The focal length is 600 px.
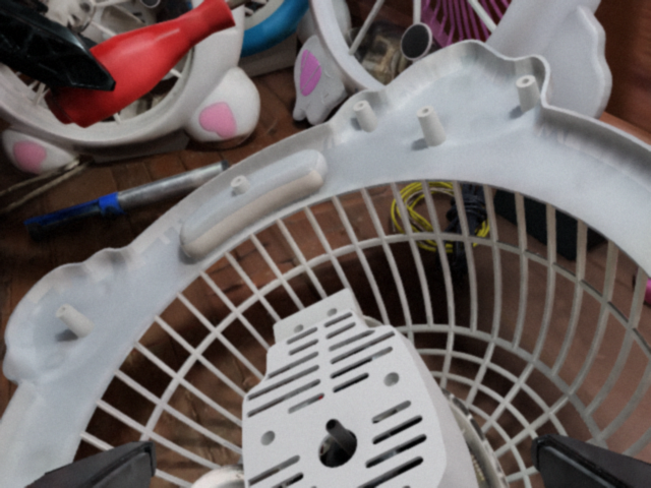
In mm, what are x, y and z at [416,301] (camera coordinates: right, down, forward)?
(52, 33, 344)

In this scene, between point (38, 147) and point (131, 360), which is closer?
point (131, 360)

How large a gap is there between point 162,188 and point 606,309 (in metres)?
0.351

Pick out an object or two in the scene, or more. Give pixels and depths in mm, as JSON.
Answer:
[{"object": "red screwdriver", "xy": [133, 73], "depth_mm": 306}, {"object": "white vented motor cover", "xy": [297, 451], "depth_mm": 207}, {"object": "white fan housing", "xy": [415, 126], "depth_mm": 270}]

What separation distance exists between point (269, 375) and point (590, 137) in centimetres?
14.9

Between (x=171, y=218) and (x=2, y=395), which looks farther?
(x=2, y=395)

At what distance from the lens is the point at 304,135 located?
0.921 ft

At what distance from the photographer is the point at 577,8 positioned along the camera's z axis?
1.031ft

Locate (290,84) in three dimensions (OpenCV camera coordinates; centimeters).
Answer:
(-3.4, -15.6, 59.1)

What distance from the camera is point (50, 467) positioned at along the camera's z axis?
226 mm

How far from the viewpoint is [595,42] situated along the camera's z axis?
310mm

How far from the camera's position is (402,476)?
18.3cm

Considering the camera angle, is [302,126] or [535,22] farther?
[302,126]

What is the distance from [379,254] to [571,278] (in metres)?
0.171

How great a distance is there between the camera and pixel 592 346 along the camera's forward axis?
219 millimetres

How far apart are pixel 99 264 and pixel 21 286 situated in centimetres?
19.1

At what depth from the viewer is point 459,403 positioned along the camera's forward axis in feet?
0.751

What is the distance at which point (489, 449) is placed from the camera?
0.212m
